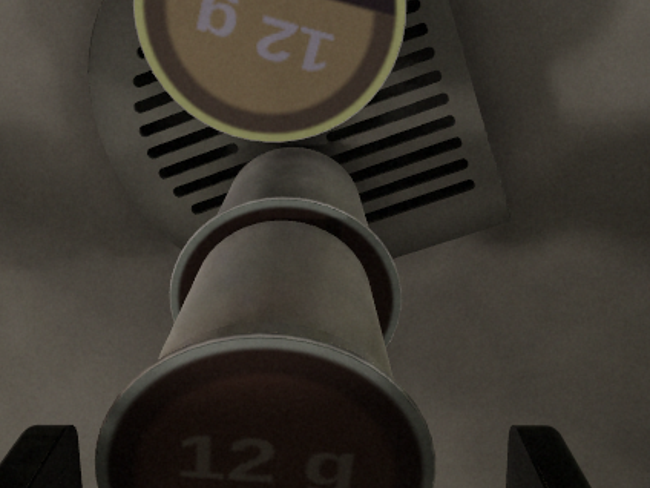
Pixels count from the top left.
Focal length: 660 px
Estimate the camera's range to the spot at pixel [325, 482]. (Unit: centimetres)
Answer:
9.9cm
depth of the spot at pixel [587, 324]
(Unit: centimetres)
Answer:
23.8cm
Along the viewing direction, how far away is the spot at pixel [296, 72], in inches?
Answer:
4.5in
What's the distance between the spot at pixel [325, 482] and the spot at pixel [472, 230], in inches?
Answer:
4.0in
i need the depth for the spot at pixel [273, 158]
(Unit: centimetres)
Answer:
16.2cm
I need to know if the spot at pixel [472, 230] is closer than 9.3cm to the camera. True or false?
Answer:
false
